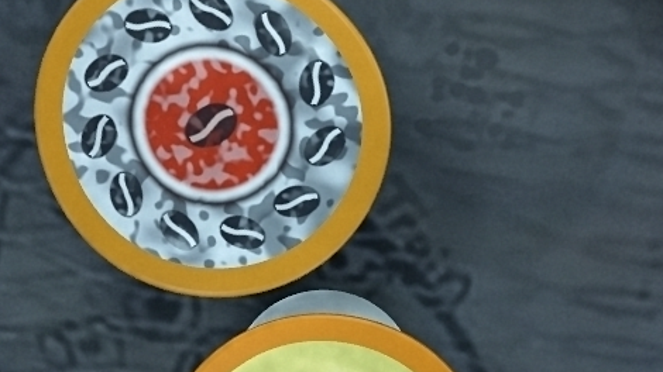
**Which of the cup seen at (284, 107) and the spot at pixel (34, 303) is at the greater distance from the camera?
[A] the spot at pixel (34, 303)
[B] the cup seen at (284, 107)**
A

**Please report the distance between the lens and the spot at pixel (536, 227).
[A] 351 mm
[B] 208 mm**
B

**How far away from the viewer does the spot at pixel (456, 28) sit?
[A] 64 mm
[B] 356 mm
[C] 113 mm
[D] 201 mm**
D

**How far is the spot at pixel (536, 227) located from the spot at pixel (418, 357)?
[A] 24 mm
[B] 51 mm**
B

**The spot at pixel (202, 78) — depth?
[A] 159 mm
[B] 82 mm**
A

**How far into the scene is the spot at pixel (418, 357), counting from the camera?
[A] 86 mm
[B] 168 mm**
B

